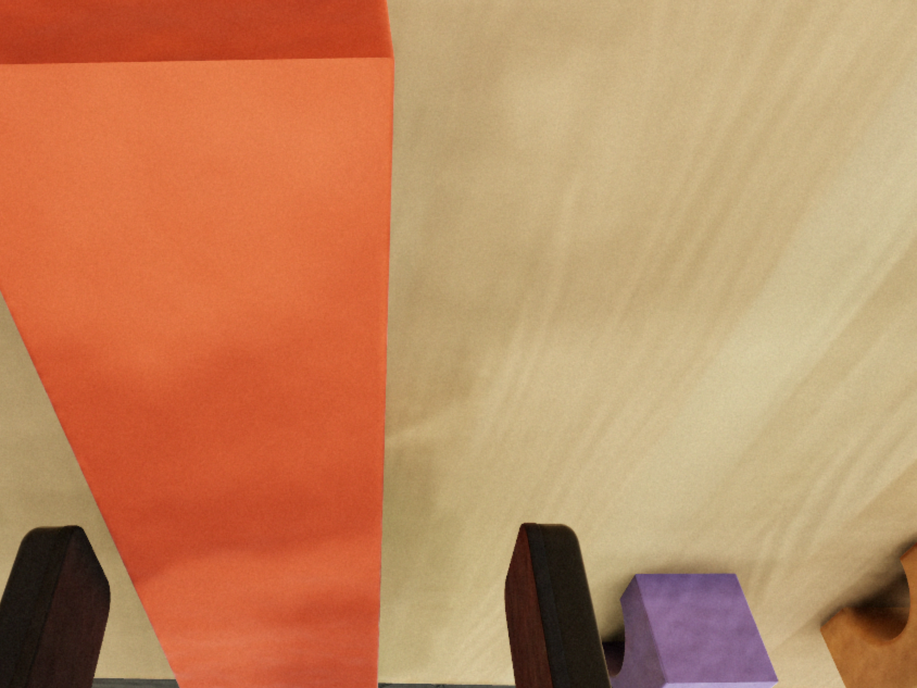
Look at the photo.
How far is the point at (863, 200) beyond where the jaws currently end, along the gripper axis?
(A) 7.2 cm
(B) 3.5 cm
A
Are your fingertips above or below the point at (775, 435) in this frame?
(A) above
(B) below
B
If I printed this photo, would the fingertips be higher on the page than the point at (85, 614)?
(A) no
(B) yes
B
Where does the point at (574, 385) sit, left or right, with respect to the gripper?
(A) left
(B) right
B
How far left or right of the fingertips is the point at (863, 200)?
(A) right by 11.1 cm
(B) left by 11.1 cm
A
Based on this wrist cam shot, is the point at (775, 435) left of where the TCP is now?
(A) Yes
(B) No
B
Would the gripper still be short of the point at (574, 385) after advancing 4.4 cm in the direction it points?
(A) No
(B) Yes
B
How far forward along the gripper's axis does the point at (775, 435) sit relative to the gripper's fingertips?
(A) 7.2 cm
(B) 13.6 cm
A
